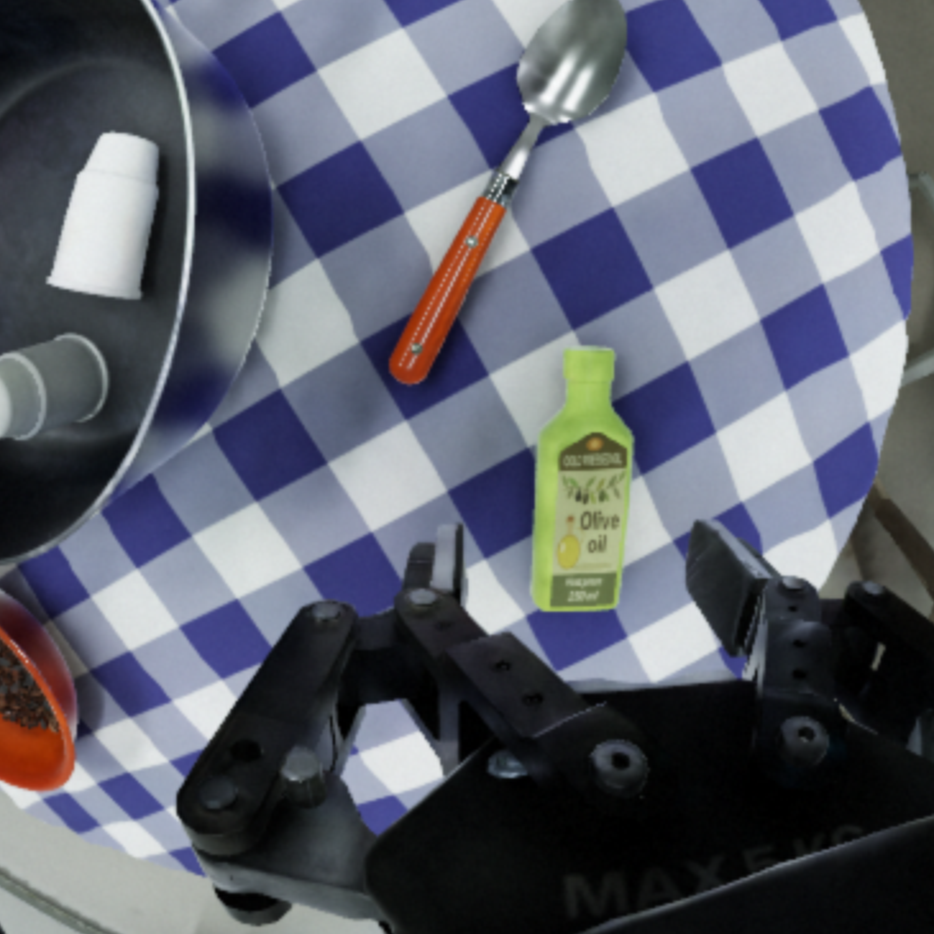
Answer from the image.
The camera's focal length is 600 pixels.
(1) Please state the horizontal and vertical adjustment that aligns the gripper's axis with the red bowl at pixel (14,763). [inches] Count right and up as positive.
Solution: [-13.3, -8.8]
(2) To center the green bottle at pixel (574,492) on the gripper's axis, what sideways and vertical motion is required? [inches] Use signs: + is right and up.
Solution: [0.6, -0.7]
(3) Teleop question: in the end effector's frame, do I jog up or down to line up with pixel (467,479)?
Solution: down
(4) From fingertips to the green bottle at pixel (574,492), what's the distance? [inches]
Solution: 3.5
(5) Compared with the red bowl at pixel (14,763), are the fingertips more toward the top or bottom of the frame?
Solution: top
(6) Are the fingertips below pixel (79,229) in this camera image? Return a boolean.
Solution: true
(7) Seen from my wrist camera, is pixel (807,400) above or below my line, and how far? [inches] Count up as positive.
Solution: 0.6
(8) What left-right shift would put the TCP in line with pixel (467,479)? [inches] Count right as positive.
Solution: -1.2
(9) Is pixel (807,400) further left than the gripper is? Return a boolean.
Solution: false
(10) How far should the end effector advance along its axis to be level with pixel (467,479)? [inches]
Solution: 4.5
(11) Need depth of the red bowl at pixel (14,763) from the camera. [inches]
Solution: 11.2
